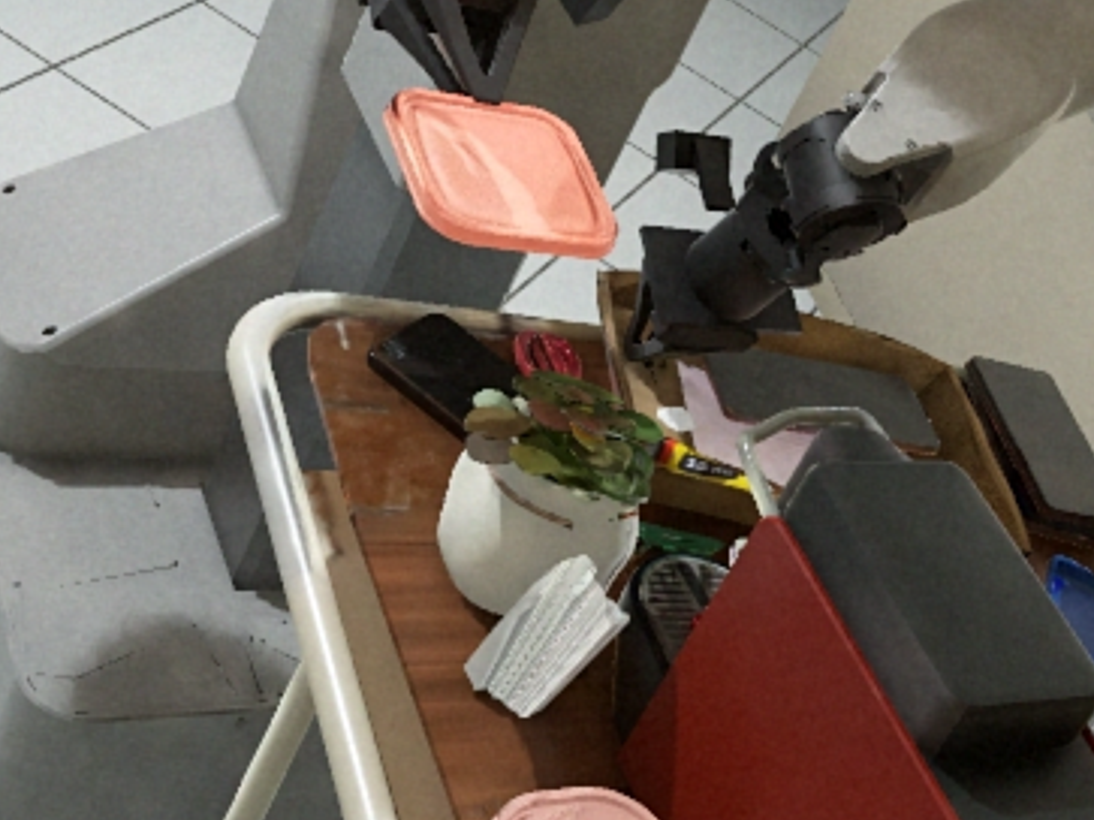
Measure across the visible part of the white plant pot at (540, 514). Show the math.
Physical size ~ 10.2 cm
Edge pixels: (452, 473), (638, 521)
Size in the image = sqrt((638 - 452)**2 + (521 - 473)**2) = 192 px
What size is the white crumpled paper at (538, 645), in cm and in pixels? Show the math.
Physical size ~ 8.0 cm
Edge pixels: (491, 693), (599, 585)
Size in the image = sqrt((599 - 491)**2 + (693 - 585)**2) = 153 px
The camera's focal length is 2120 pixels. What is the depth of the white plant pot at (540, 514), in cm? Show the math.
Distance from the camera = focal length * physical size / size in the image = 2120 * 10.2 / 192 = 112.6 cm
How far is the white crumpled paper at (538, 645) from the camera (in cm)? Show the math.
Distance from the camera = focal length * physical size / size in the image = 2120 * 8.0 / 153 = 110.8 cm
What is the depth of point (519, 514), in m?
1.092
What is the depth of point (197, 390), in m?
1.783
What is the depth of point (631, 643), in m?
1.085
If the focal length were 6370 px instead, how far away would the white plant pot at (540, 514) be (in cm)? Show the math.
Distance from the camera = focal length * physical size / size in the image = 6370 * 10.2 / 192 = 338.4 cm
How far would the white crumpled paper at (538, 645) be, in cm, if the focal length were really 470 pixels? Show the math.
Distance from the camera = focal length * physical size / size in the image = 470 * 8.0 / 153 = 24.6 cm
